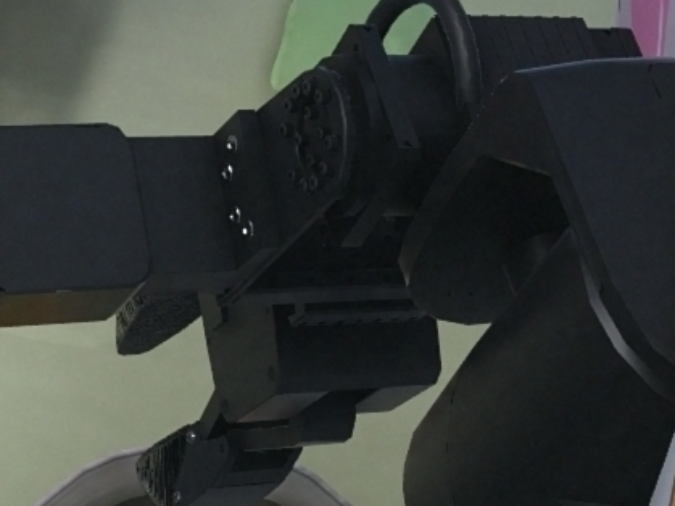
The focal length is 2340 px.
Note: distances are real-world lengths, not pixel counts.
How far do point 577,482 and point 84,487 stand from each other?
397mm

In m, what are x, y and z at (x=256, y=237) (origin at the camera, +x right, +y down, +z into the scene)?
(-0.021, -0.004, 0.606)

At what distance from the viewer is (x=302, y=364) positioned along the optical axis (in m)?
0.67

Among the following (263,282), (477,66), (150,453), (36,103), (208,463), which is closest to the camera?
(477,66)

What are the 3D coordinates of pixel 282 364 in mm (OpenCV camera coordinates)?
(-16, 32, 669)

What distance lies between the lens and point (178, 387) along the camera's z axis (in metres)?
1.05

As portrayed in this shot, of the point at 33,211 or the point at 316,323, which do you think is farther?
the point at 316,323

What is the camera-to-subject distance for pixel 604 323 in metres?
0.51

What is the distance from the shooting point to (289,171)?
1.948ft

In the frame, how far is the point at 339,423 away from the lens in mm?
702

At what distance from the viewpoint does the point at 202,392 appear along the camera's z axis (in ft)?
3.45

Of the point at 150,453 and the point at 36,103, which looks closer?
the point at 150,453

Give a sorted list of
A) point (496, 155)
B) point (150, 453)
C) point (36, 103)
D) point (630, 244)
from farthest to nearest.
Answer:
1. point (36, 103)
2. point (150, 453)
3. point (496, 155)
4. point (630, 244)

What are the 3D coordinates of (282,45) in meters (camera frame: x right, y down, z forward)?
(-0.025, -0.096, 1.090)

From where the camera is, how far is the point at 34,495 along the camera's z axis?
40.66 inches

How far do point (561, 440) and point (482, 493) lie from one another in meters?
0.04

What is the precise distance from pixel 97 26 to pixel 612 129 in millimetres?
607

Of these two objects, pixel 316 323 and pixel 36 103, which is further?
pixel 36 103

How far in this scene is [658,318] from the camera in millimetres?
498

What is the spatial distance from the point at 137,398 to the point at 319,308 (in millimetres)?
405

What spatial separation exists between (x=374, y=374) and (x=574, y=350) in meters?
0.17

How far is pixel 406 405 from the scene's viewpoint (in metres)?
1.06

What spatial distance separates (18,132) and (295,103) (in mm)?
73
